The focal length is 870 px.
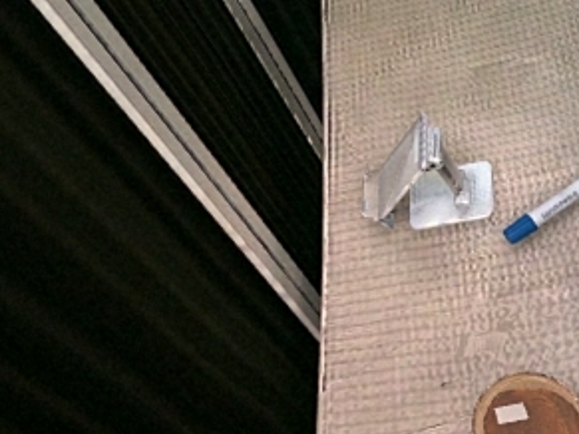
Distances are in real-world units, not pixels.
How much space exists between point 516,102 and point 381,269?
21.7 cm

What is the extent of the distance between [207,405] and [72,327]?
0.186m

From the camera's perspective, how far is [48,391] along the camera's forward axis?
1.647ft

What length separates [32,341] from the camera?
1.615ft

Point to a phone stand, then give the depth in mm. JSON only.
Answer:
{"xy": [470, 196], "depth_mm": 816}

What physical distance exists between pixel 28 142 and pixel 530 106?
53.2cm

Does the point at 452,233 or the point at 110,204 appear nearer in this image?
the point at 110,204

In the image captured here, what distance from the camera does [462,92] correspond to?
89.3 centimetres

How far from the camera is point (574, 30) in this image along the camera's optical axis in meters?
0.882

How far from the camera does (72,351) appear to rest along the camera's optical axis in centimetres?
52.5

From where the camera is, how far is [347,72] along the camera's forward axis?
965 mm

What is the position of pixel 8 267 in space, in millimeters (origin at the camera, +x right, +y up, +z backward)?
(-156, -28, -478)

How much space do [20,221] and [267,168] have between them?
506 millimetres

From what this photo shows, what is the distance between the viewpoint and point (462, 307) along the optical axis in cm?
77.5

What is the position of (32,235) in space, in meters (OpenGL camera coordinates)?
(-0.148, -0.011, -0.495)

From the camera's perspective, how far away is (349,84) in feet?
3.134
